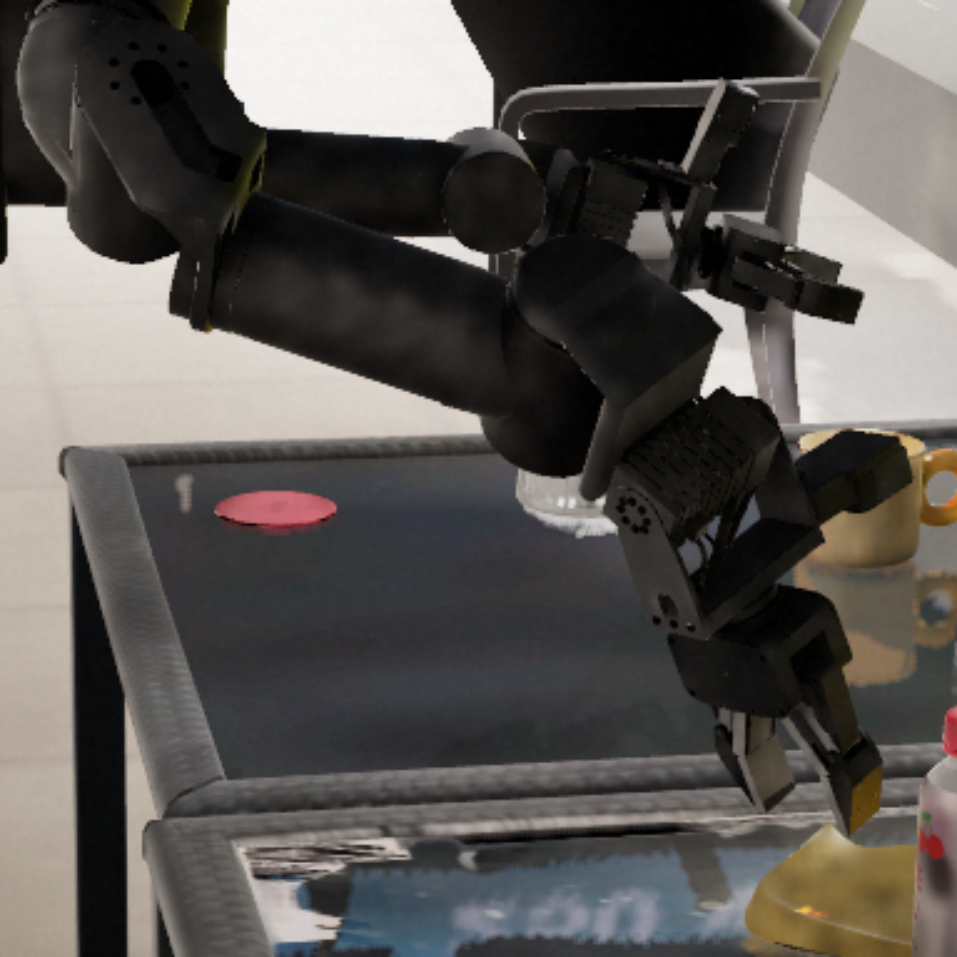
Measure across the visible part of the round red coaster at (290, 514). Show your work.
Actual size ≈ 9.1 cm
Edge pixels: (217, 509), (336, 509)
Size in pixels = 336 − 217 = 119 px
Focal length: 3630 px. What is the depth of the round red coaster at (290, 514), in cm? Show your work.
Distance from the camera = focal length × actual size / size in pixels = 3630 × 9.1 / 119 = 277.6 cm
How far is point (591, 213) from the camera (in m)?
2.716
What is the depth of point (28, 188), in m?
2.314
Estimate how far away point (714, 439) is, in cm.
187.4
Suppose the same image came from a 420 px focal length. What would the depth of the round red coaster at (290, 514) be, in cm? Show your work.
Distance from the camera = focal length × actual size / size in pixels = 420 × 9.1 / 119 = 32.1 cm
